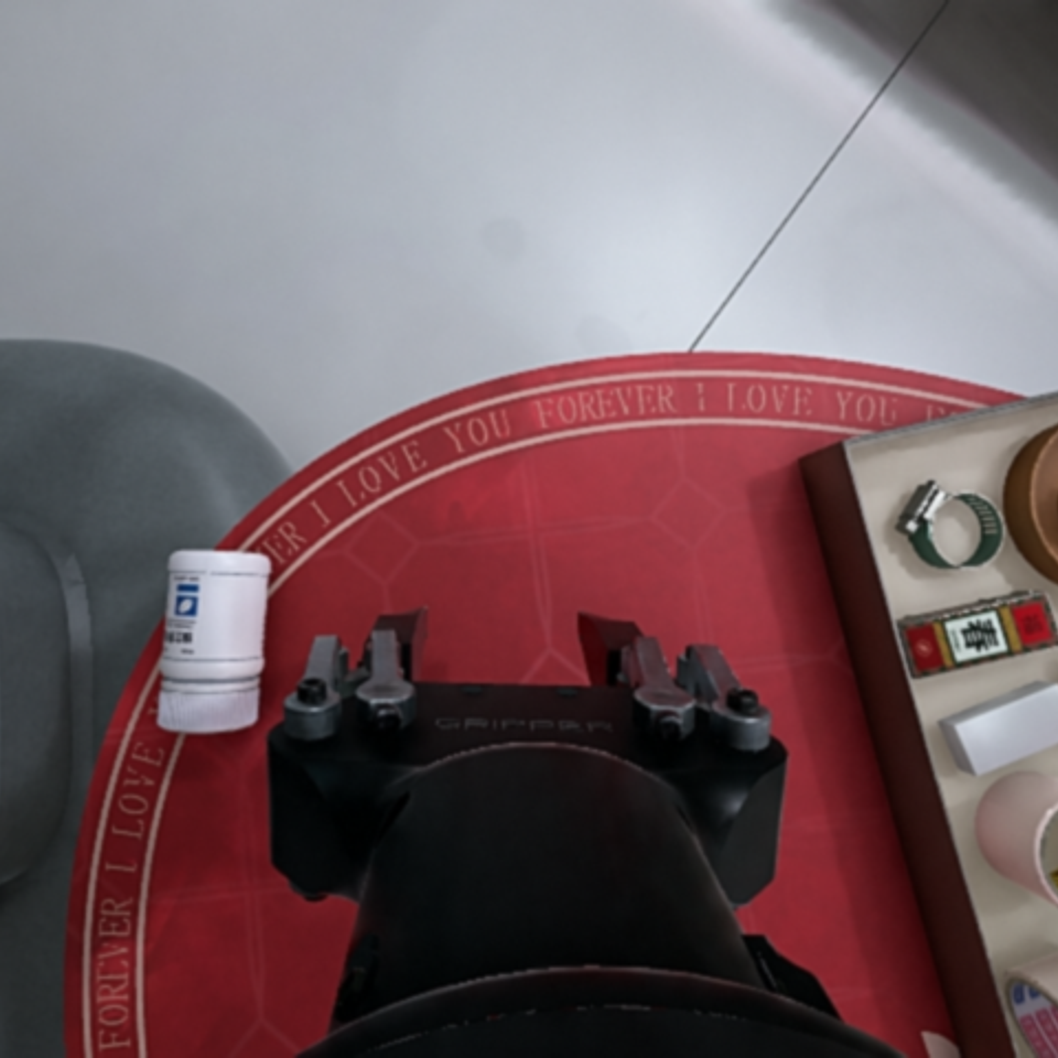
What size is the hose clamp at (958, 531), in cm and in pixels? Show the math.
Physical span ≈ 4.3 cm
Endpoints: (905, 505), (998, 551)
Span in the image = sqrt((998 - 905)^2 + (551 - 505)^2) = 104 px
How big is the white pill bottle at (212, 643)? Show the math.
Physical span ≈ 7.1 cm
Endpoints: (206, 733), (219, 551)
Span in the image = sqrt((219 - 206)^2 + (733 - 551)^2) = 182 px
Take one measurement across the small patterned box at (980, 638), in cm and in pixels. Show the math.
Physical span ≈ 2.6 cm
Endpoints: (972, 602), (986, 663)
Span in the image = sqrt((986 - 972)^2 + (663 - 602)^2) = 63 px
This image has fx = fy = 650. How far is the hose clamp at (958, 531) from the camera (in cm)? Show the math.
Distance from the camera = focal length * physical span / span in the image = 650 * 4.3 / 104 = 26.9 cm
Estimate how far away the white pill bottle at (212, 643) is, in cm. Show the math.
Distance from the camera = focal length * physical span / span in the image = 650 * 7.1 / 182 = 25.4 cm
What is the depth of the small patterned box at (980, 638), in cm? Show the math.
Distance from the camera = focal length * physical span / span in the image = 650 * 2.6 / 63 = 26.8 cm
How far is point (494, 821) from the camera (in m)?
0.073
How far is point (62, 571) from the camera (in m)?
0.448
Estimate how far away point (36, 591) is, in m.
0.421
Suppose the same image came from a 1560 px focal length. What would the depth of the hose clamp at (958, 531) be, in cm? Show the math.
Distance from the camera = focal length * physical span / span in the image = 1560 * 4.3 / 104 = 64.5 cm
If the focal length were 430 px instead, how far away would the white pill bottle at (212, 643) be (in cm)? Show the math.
Distance from the camera = focal length * physical span / span in the image = 430 * 7.1 / 182 = 16.8 cm
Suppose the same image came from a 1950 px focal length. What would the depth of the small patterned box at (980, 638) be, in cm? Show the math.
Distance from the camera = focal length * physical span / span in the image = 1950 * 2.6 / 63 = 80.5 cm
